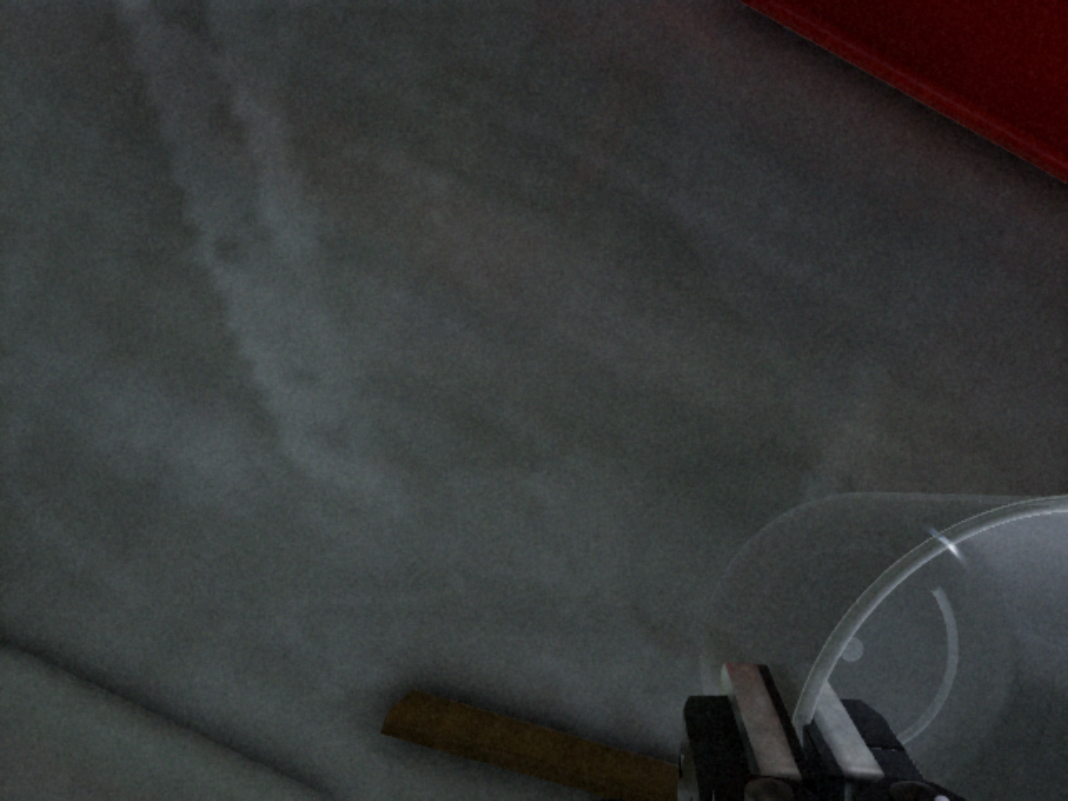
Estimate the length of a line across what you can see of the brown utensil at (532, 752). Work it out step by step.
Actual size ≈ 1.2 cm
Opposite edges: (526, 774), (540, 726)
Size in pixels = √((540 - 526)² + (774 - 726)²) = 50 px
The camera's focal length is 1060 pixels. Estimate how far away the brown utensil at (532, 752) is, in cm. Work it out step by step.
Distance = focal length · actual size / size in pixels = 1060 · 1.2 / 50 = 25.4 cm
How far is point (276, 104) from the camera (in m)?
0.258
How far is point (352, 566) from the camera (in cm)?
26.5
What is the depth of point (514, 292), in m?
0.264
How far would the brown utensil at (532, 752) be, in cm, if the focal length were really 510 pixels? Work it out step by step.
Distance = focal length · actual size / size in pixels = 510 · 1.2 / 50 = 12.2 cm
